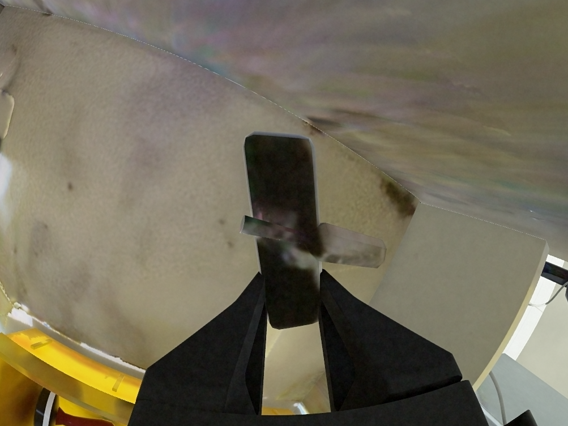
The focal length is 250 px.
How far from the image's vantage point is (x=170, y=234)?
12.2 centimetres

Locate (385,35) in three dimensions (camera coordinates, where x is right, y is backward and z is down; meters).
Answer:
(0.021, -0.041, -0.037)

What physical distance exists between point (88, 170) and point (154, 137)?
1.67 inches

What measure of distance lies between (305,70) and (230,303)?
123 millimetres

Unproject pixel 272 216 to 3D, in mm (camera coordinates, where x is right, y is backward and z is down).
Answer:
(-4, -97, 1)

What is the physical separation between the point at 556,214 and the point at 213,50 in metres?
0.14

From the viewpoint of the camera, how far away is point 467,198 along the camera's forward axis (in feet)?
0.33

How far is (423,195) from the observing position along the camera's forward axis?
0.14 metres

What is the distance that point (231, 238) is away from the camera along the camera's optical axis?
0.13 meters

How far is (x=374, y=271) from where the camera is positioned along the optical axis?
15.7cm

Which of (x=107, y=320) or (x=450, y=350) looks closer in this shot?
(x=450, y=350)

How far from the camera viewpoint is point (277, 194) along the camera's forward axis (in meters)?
0.10

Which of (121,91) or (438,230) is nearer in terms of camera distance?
(121,91)

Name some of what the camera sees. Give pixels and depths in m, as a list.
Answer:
- black rectangular case (291,289): 0.104 m

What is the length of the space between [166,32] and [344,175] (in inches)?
4.62

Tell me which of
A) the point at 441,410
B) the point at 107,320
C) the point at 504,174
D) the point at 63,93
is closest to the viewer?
the point at 441,410

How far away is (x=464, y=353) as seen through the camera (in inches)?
3.34

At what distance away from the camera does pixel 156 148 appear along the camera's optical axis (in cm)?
11.3
